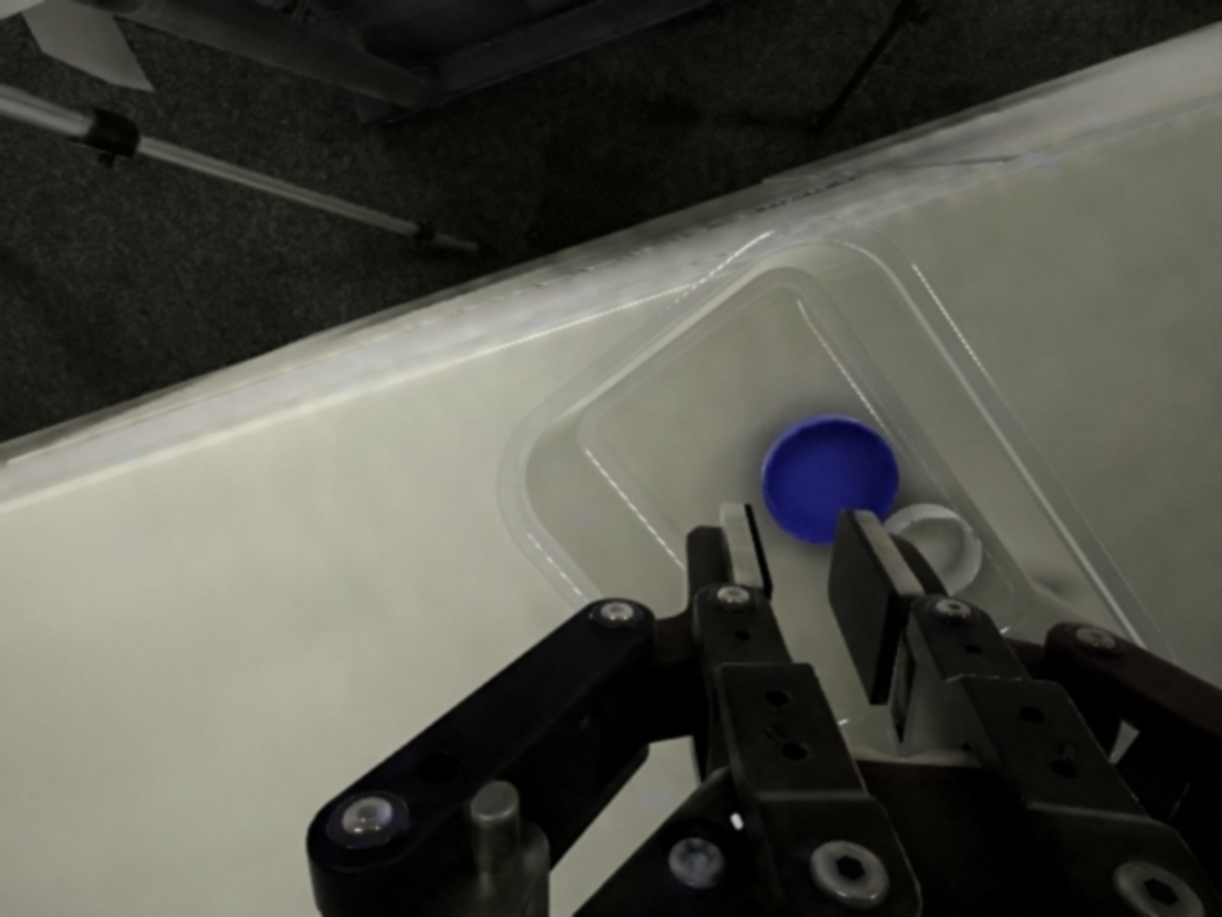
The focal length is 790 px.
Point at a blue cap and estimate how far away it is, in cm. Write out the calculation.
Location: (821, 449)
Edge pixels: (766, 506), (889, 447)
Apparent span = √((889 - 766)² + (506 - 447)²) = 136 px
Real span ≈ 4.0 cm
Depth = focal length × real span / apparent span = 790 × 4.0 / 136 = 23.2 cm
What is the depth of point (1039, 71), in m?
1.002
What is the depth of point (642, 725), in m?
0.117
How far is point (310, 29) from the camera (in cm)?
66.1
